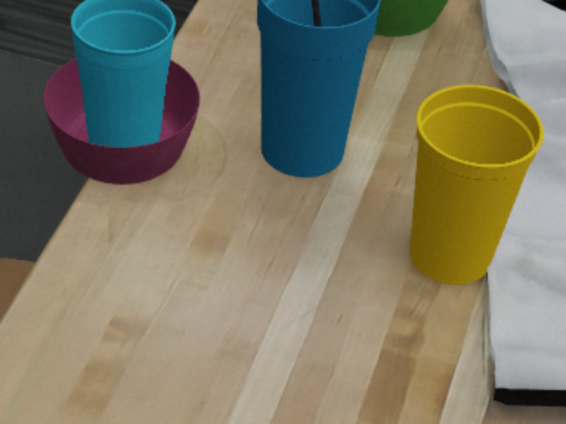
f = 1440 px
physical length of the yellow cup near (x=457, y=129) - 14.1 cm
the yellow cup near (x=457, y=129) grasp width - 7.2 cm
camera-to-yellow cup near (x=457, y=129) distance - 102.7 cm
